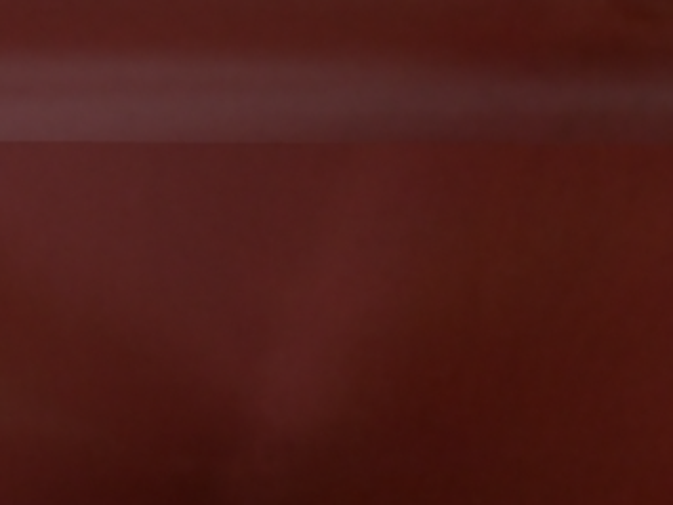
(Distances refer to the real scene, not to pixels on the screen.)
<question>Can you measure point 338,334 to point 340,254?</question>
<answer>~0.5 centimeters</answer>
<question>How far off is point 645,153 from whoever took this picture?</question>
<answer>Somewhere near 8.3 centimeters.</answer>
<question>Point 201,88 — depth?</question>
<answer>Close to 8.2 centimeters.</answer>
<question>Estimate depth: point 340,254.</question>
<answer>Estimated at 8.6 centimeters.</answer>
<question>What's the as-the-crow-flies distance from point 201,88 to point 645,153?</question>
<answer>That's roughly 2.5 centimeters.</answer>
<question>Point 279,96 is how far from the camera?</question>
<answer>Close to 8.2 centimeters.</answer>
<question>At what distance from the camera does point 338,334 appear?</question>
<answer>Looks like 8.8 centimeters.</answer>
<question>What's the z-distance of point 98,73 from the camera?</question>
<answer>That's 8.2 centimeters.</answer>
